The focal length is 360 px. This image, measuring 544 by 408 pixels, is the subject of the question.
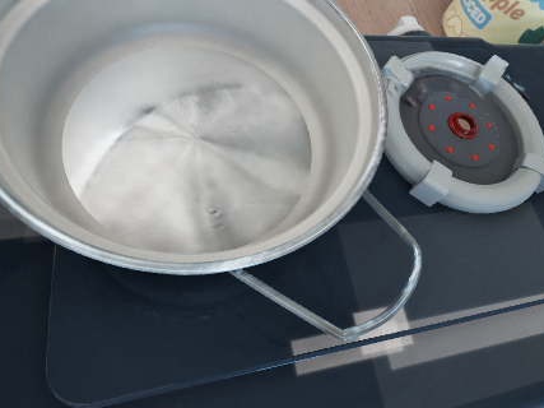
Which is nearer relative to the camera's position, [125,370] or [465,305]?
[125,370]

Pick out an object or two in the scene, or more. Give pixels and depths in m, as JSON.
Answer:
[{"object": "silver metal pot", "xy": [173, 111], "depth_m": 0.116}]

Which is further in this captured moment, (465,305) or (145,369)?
(465,305)

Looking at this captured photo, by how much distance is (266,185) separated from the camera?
113 millimetres

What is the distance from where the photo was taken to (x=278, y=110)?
12.5 cm

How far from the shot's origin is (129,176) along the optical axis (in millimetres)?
105

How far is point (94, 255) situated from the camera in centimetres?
6.5

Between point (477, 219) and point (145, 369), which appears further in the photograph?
point (477, 219)

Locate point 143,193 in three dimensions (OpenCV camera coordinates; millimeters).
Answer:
(-37, -3, 104)

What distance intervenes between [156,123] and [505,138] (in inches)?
5.76

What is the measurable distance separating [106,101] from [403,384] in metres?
0.129

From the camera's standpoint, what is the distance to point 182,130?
114 millimetres

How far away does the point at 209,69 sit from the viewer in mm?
126

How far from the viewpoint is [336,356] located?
0.363 feet

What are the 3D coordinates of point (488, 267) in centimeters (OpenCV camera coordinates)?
(8.0, 2.3, 13.1)

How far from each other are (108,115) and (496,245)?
14.5cm

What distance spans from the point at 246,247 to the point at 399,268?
69mm

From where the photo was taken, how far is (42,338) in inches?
3.84
